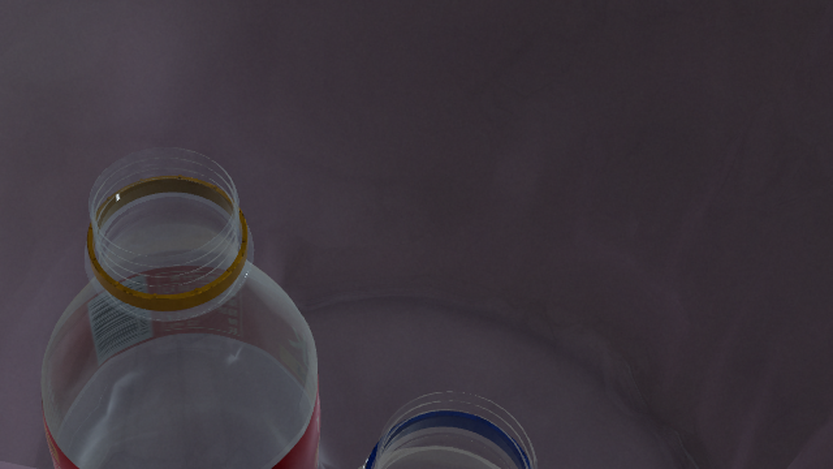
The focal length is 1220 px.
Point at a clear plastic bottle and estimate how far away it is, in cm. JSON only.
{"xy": [151, 378], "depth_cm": 23.7}
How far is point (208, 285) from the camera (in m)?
0.23
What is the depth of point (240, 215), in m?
0.23
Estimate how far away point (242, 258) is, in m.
0.23
